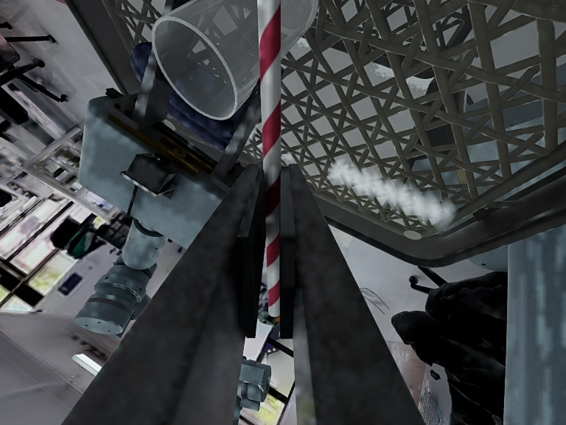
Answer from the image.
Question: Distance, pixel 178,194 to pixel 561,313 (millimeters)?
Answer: Approximately 641 millimeters.

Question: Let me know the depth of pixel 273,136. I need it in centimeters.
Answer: Approximately 7.8 centimeters.

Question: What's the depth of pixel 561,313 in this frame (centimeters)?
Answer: Approximately 40.6 centimeters.

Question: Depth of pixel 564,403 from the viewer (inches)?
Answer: Approximately 13.8 inches.

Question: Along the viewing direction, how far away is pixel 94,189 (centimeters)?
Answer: Approximately 22.1 centimeters.

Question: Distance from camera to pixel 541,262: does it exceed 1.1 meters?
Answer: No.

